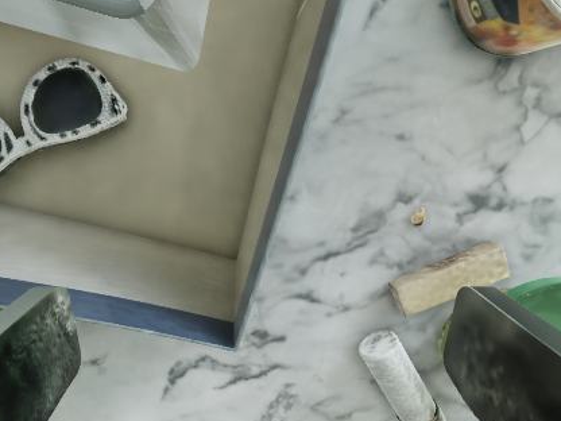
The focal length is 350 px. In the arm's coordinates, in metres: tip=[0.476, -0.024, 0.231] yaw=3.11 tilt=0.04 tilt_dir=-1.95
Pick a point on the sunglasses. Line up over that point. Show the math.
Sunglasses: pixel (104, 104)
Where the gripper would land: (249, 200)
Error right in the image ≈ -0.086 m
Error up in the image ≈ 0.059 m
Image right, in the arm's axes = (cos(yaw), sin(yaw)) = (cos(3.11), sin(3.11)) = (-1.000, 0.032)
Image up, in the arm's axes = (-sin(yaw), cos(yaw)) = (-0.032, -1.000)
Move = error right * image right + error up * image up = -0.086 * (-1.000, 0.032) + 0.059 * (-0.032, -1.000) = (0.084, -0.062) m
New position = tip + move = (0.476, -0.024) + (0.084, -0.062) = (0.560, -0.086) m
Distance to move = sqrt(0.084^2 + (-0.062)^2) = 0.104 m
Lined up before the move (within 0.02 m)? 0.104 >= 0.02, so no
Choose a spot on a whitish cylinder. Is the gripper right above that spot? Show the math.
Whitish cylinder: pixel (424, 416)
Where the gripper would land: (249, 200)
Error right in the image ≈ 0.128 m
Error up in the image ≈ -0.156 m
Image right, in the arm's axes = (cos(yaw), sin(yaw)) = (cos(3.11), sin(3.11)) = (-1.000, 0.032)
Image up, in the arm's axes = (-sin(yaw), cos(yaw)) = (-0.032, -1.000)
Move = error right * image right + error up * image up = 0.128 * (-1.000, 0.032) + (-0.156) * (-0.032, -1.000) = (-0.123, 0.160) m
New position = tip + move = (0.476, -0.024) + (-0.123, 0.160) = (0.353, 0.136) m
Distance to move = sqrt((-0.123)^2 + 0.160^2) = 0.202 m
Lined up (within 0.02 m)? 0.202 >= 0.02, so no
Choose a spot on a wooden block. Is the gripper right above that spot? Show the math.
Wooden block: pixel (488, 259)
Where the gripper would land: (249, 200)
Error right in the image ≈ 0.161 m
Error up in the image ≈ -0.039 m
Image right, in the arm's axes = (cos(yaw), sin(yaw)) = (cos(3.11), sin(3.11)) = (-1.000, 0.032)
Image up, in the arm's axes = (-sin(yaw), cos(yaw)) = (-0.032, -1.000)
Move = error right * image right + error up * image up = 0.161 * (-1.000, 0.032) + (-0.039) * (-0.032, -1.000) = (-0.160, 0.044) m
New position = tip + move = (0.476, -0.024) + (-0.160, 0.044) = (0.316, 0.020) m
Distance to move = sqrt((-0.160)^2 + 0.044^2) = 0.166 m
Lined up (within 0.02 m)? 0.166 >= 0.02, so no
